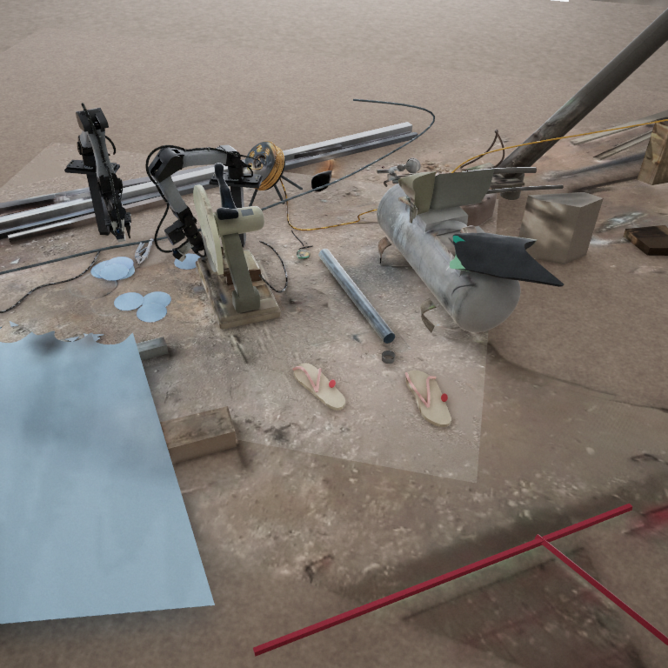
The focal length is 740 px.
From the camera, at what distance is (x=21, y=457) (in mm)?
2244

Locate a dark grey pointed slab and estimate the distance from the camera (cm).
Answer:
[492, 252], 261.5 cm

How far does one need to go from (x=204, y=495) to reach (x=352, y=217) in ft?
5.570

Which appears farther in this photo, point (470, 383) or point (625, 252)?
point (625, 252)

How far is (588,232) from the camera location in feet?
10.523

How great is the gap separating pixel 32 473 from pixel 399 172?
2.413 m

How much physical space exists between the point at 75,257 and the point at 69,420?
1.051m

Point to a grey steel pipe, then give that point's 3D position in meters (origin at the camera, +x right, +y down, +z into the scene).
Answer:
(330, 262), at (-0.013, -0.305, 3.128)

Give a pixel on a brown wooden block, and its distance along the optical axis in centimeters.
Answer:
(199, 431), 234.7 centimeters

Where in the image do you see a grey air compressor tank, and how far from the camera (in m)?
[410,224], 2.953 m

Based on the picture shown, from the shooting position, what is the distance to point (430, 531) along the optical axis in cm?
217.7

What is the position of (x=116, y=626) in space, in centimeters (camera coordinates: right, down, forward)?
(-57.1, 76.7, 192.9)

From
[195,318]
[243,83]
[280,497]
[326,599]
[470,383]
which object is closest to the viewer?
[326,599]

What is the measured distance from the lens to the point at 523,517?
2.226m

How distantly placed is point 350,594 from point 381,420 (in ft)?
2.156

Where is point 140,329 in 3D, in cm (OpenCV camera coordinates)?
(-74.6, -1.8, 283.6)

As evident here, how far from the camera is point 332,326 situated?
9.449ft

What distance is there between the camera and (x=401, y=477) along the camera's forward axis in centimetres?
232.6

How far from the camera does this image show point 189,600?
6.252ft

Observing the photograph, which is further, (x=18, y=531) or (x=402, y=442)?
(x=402, y=442)

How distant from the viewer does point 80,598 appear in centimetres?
190.1
